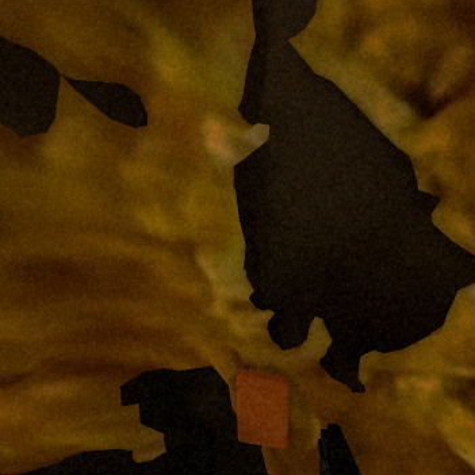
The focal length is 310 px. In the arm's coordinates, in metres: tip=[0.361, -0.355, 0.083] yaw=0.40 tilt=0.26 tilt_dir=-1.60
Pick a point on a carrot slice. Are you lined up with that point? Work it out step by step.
Carrot slice: pixel (253, 395)
Spot straight below the gripper: (274, 404)
Gap right in the picture ≈ -0.007 m
Gap up in the picture ≈ 0.004 m
Picture right, in the arm's axes = (cos(yaw), sin(yaw)) = (cos(0.40), sin(0.40)) = (0.921, 0.389)
Picture up, in the arm's axes = (-sin(yaw), cos(yaw)) = (-0.389, 0.921)
Move = gap right * picture right + gap up * picture up = -0.007 * (0.921, 0.389) + 0.004 * (-0.389, 0.921) = (-0.008, 0.001) m
New position = tip + move = (0.361, -0.355) + (-0.008, 0.001) = (0.353, -0.354) m
Length of the move = sqrt((-0.008)^2 + 0.001^2) = 0.008 m
Lined up (within 0.02 m)? 0.008 < 0.02, so yes
